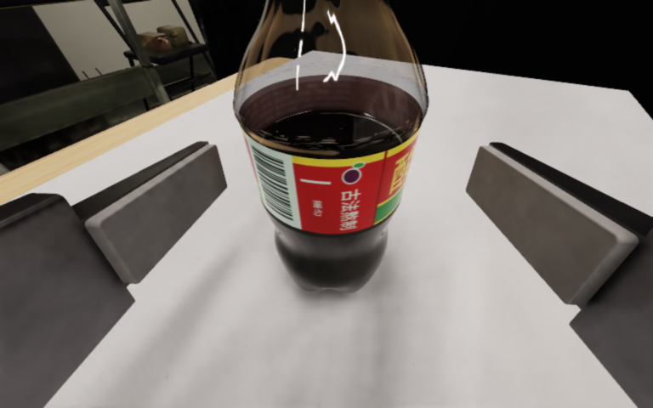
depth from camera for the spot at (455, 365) About 11.1 centimeters.
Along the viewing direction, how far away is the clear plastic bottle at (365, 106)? Its depth is about 5.5 centimeters.
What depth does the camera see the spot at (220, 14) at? Depth: 107.7 centimeters.
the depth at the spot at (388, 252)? 15.4 centimeters, roughly.
